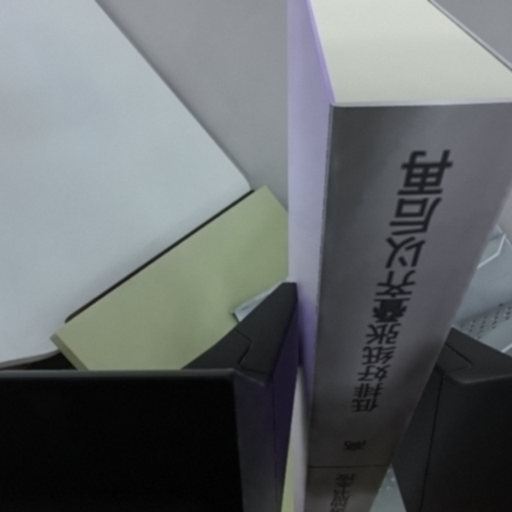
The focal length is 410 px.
Query: how far to strafe and how far to raise or lower to aim at point [155, 356]
I need it in centimeters. Tell me briefly.
Result: Just 12.8 cm left and 17.7 cm down.
Query: Estimate the straight-line distance from the gripper tips to point [204, 238]. I need it in centimeters. Tell me briefly.
Result: Approximately 39.4 cm.
Query: Along the approach vector, what's the offset from the TCP to point [155, 356]? I need it in centimeters. Tell me briefly.
Result: About 21.1 cm.
